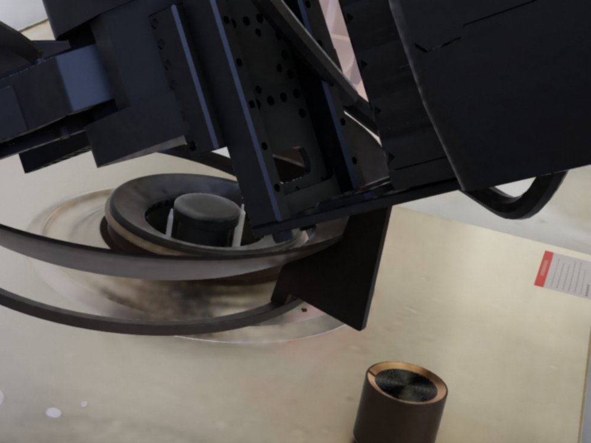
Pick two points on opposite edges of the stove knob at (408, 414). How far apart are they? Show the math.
Physical span ≈ 4.0 cm
Edge pixels: (359, 402), (440, 423)
Span in pixels = sqrt((440 - 359)^2 + (423 - 402)^2) = 84 px
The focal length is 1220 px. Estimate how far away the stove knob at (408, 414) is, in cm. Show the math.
Distance from the camera = focal length * physical span / span in pixels = 1220 * 4.0 / 84 = 58.1 cm
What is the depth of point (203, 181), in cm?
82.0
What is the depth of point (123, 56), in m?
0.35
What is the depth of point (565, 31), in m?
0.21
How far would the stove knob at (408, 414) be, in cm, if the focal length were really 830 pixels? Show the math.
Distance from the camera = focal length * physical span / span in pixels = 830 * 4.0 / 84 = 39.5 cm
